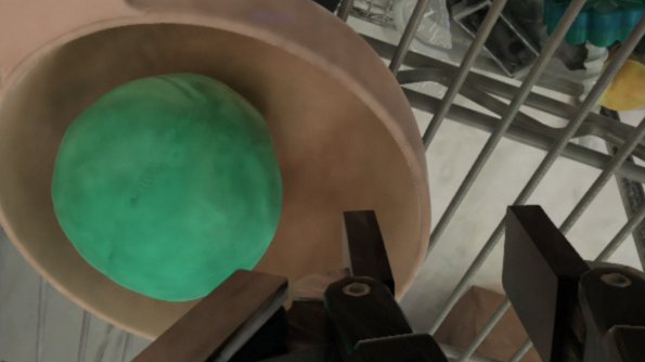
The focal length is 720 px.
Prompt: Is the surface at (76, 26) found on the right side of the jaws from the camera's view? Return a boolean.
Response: False

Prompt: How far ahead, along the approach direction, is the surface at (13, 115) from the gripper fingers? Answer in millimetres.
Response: About 32mm

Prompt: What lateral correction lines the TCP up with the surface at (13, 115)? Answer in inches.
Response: 4.3in left

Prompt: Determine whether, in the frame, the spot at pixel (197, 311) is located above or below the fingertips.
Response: Below

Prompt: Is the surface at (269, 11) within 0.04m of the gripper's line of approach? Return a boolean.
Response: False

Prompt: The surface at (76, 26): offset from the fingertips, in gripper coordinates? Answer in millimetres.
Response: 81mm left, 50mm up, 5mm forward

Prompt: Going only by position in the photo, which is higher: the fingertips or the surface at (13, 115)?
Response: The surface at (13, 115)

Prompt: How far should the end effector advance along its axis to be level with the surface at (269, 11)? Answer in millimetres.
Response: About 9mm

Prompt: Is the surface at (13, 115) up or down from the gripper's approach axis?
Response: Up

